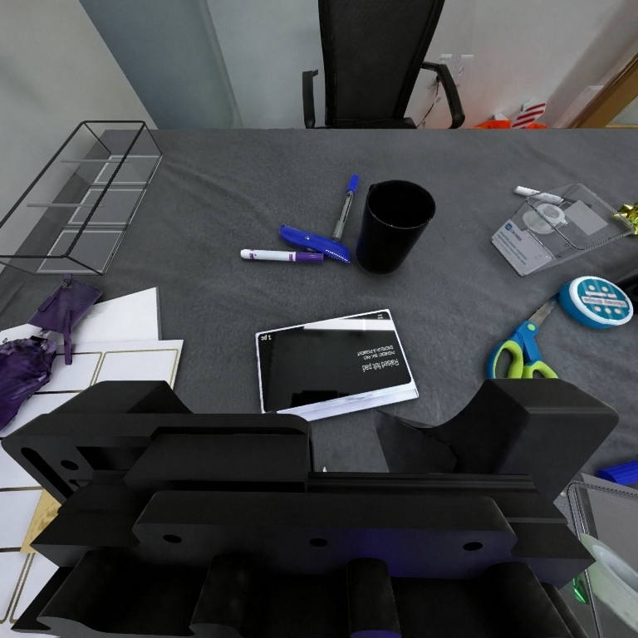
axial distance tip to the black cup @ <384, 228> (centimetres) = 14.6
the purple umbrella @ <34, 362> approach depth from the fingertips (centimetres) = 8.4
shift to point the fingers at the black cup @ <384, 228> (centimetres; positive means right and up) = 6.7, 13.2
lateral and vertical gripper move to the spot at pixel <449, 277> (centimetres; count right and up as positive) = 20.2, 6.2
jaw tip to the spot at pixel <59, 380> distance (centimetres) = 36.7
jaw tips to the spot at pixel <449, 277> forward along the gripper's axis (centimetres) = 21.7
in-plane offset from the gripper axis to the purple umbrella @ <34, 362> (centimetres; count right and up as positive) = -36.2, -2.0
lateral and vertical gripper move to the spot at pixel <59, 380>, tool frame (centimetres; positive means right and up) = -35.3, -5.2
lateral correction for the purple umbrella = left
